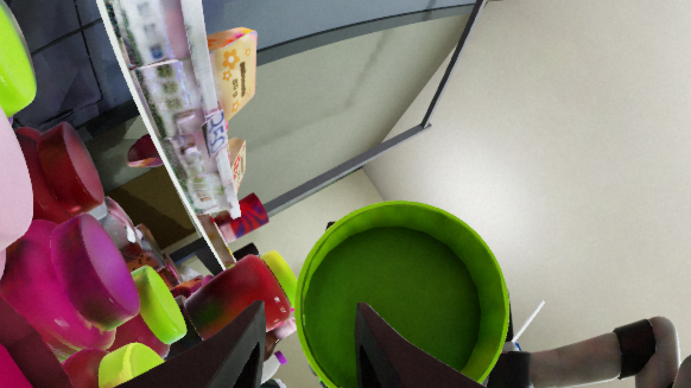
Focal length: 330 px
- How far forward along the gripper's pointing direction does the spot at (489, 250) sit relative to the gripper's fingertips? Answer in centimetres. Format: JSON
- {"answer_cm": 2.2}
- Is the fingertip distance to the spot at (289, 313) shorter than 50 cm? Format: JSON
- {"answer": true}
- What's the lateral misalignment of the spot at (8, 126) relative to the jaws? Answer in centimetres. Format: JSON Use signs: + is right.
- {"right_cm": -16.2}
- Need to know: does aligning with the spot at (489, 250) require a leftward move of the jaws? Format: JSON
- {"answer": false}
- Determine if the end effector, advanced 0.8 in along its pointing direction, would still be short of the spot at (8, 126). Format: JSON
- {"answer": true}
